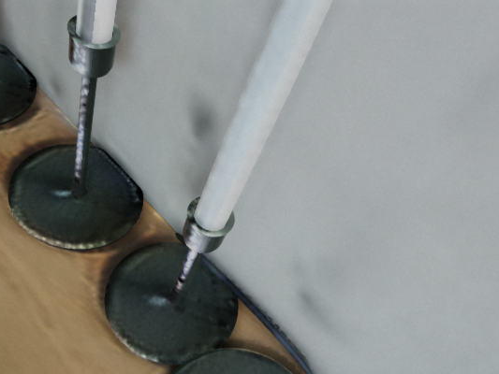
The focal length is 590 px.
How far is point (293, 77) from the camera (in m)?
0.29
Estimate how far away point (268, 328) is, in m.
0.53
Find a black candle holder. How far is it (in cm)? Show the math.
Pixel: (157, 328)
Edges: (150, 245), (228, 338)
Apparent size = √((228 - 150)² + (338 - 245)²) = 121 px
True size ≈ 11.2 cm
Depth = focal length × true size / apparent size = 590 × 11.2 / 121 = 54.6 cm
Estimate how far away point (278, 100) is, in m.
0.30
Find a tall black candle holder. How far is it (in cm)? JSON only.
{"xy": [51, 204], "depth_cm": 52.5}
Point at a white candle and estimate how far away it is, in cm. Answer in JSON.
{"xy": [279, 46], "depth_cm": 27.1}
